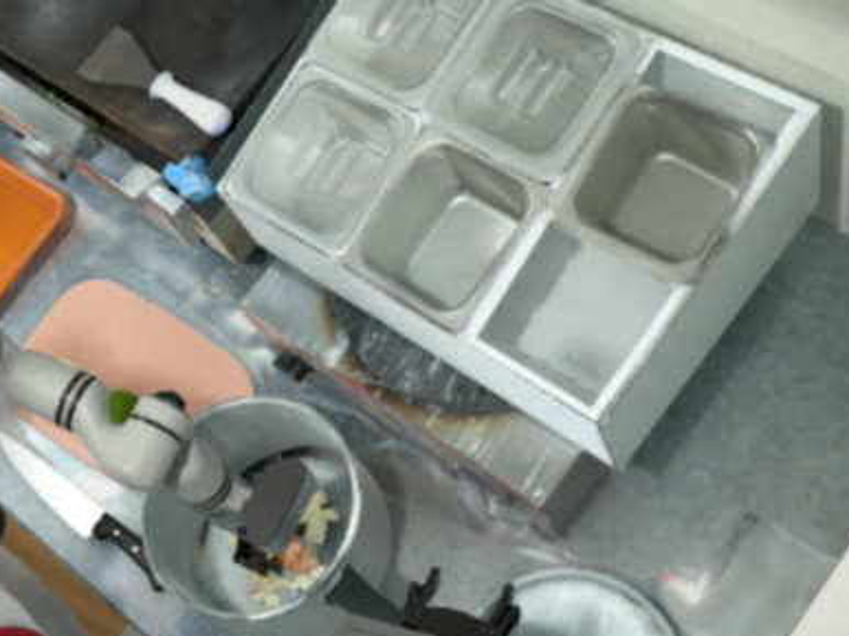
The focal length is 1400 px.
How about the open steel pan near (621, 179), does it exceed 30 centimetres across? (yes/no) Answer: No.
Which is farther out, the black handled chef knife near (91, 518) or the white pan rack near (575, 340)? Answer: The black handled chef knife.
